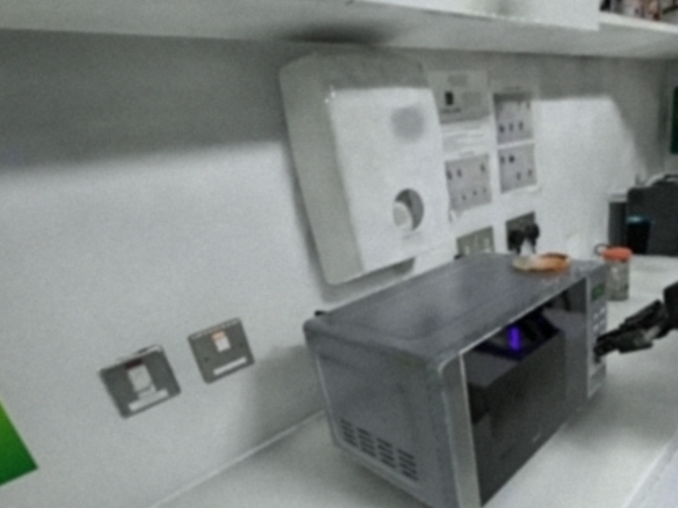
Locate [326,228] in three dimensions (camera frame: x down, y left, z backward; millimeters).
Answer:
(-37, 10, -836)

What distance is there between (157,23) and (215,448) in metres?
0.629

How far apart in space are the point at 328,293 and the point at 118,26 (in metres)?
0.481

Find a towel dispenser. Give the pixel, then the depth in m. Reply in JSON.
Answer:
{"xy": [370, 155], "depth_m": 0.774}

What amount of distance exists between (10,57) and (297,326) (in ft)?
1.652

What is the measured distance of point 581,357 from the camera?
0.663m

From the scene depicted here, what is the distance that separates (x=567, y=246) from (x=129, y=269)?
1.249 m

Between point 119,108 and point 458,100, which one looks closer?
point 119,108

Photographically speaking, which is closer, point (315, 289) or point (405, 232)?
point (405, 232)

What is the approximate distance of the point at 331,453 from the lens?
76.6cm

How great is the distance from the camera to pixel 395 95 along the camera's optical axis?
79.7cm

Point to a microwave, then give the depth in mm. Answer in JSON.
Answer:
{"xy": [473, 376], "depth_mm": 499}

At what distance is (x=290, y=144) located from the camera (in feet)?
2.787

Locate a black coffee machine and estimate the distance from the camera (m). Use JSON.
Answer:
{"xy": [655, 209], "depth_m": 1.364}

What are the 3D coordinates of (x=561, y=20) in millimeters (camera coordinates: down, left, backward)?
(-407, -398, -793)

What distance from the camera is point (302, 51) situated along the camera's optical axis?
2.801ft

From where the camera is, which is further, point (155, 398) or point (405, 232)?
point (405, 232)

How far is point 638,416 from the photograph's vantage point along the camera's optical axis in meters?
0.639

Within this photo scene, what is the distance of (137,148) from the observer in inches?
28.74

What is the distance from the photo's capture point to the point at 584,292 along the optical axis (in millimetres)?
649

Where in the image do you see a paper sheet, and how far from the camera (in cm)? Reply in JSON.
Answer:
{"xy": [510, 129], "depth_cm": 117.7}
